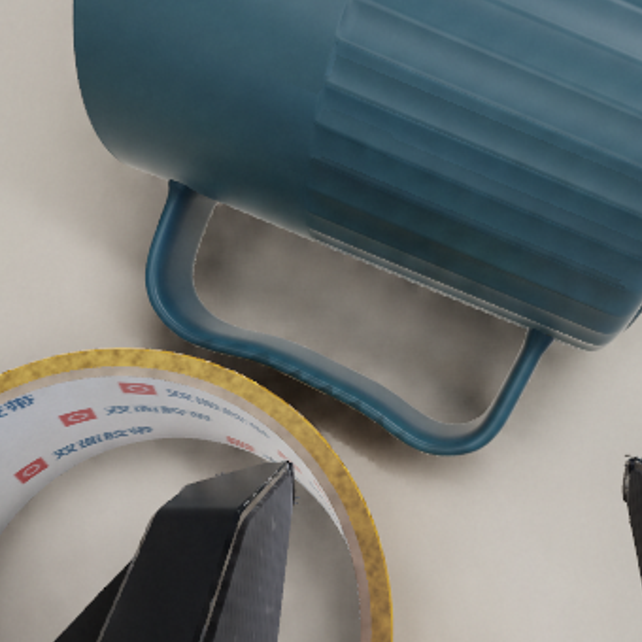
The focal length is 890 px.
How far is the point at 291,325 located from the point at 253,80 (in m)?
0.064

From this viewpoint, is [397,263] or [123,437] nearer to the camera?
[397,263]

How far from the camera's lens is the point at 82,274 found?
0.196 metres

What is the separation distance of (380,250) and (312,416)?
1.76 inches

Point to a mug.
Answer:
(355, 61)

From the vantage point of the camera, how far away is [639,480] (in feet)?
0.307

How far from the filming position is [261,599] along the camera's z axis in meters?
0.080

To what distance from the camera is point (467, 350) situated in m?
0.183

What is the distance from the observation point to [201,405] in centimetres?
15.2

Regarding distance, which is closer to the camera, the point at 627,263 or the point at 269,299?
the point at 627,263

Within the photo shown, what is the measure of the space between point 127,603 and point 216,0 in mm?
95

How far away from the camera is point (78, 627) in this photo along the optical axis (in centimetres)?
7.0

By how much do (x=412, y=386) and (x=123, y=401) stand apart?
58 mm

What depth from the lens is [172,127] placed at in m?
0.148

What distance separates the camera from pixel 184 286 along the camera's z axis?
180 millimetres

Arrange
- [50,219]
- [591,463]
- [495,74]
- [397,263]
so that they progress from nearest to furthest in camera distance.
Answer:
[495,74] < [397,263] < [591,463] < [50,219]

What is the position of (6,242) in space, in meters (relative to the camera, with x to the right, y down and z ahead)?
(-0.067, -0.016, 0.200)

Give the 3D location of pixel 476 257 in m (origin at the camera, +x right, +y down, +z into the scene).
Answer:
(0.024, -0.010, 0.139)
